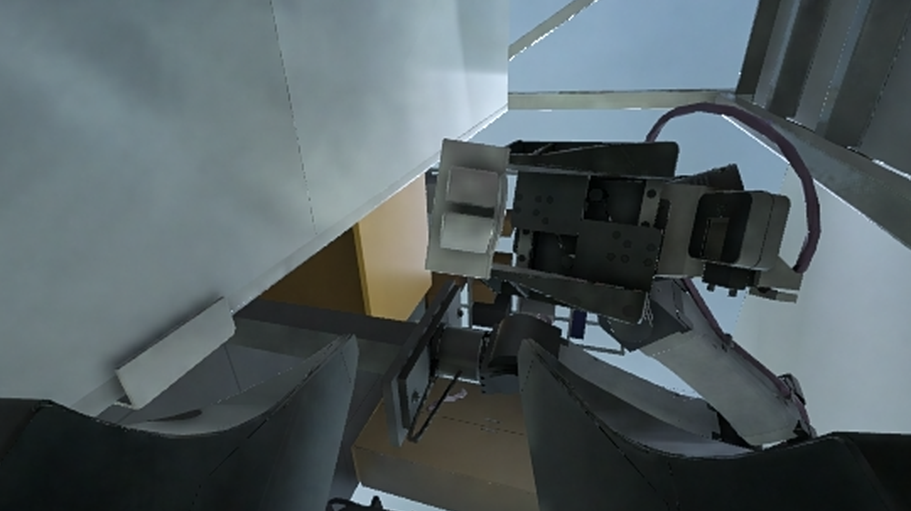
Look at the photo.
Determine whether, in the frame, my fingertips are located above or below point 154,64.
Below.

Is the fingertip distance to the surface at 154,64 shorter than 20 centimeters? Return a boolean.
True

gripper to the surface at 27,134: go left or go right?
Left.

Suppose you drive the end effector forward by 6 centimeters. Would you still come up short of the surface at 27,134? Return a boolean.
False

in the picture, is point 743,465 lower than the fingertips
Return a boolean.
True.

